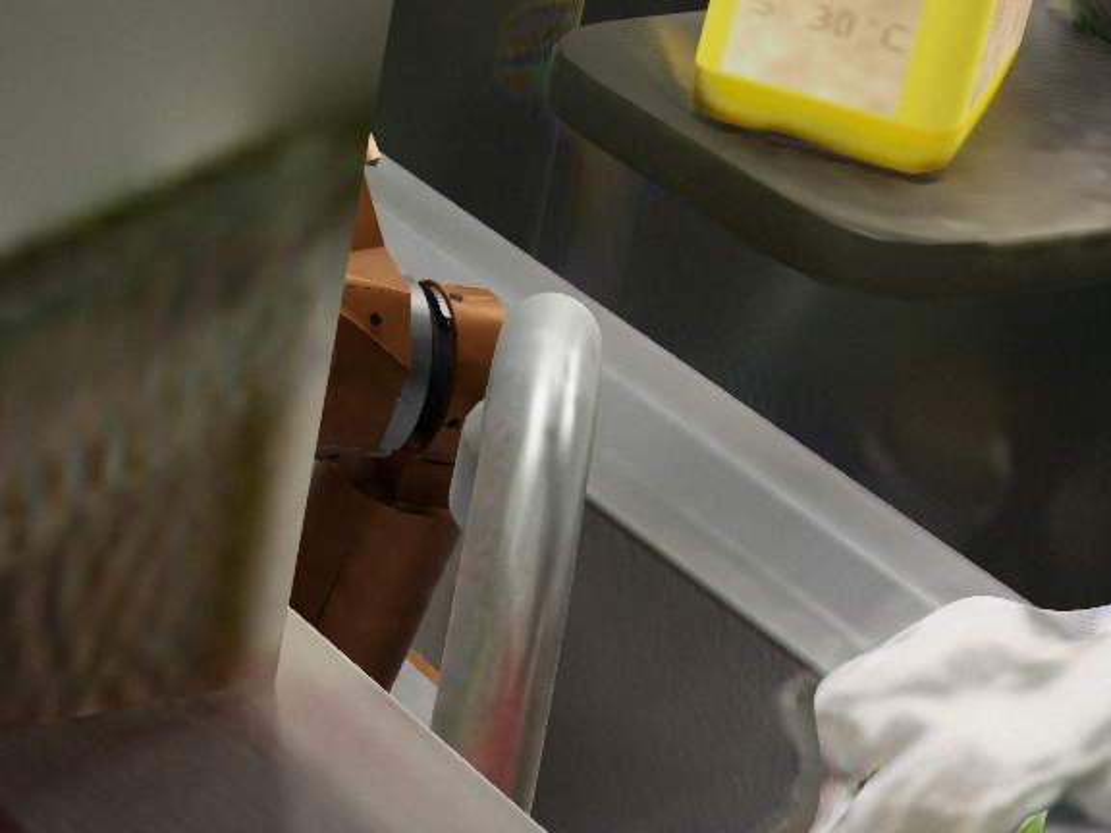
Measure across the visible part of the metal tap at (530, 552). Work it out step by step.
Physical size: about 1.8 cm
Opposite edges: (463, 542), (574, 559)
Size in the image = sqrt((574 - 463)^2 + (559 - 542)^2) = 112 px
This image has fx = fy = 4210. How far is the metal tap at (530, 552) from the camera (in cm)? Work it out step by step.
Depth = focal length * physical size / size in the image = 4210 * 1.8 / 112 = 67.7 cm
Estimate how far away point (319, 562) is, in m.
1.105
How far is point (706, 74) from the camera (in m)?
1.914
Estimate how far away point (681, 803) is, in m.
1.293
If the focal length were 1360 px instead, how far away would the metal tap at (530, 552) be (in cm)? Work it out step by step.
Depth = focal length * physical size / size in the image = 1360 * 1.8 / 112 = 21.9 cm
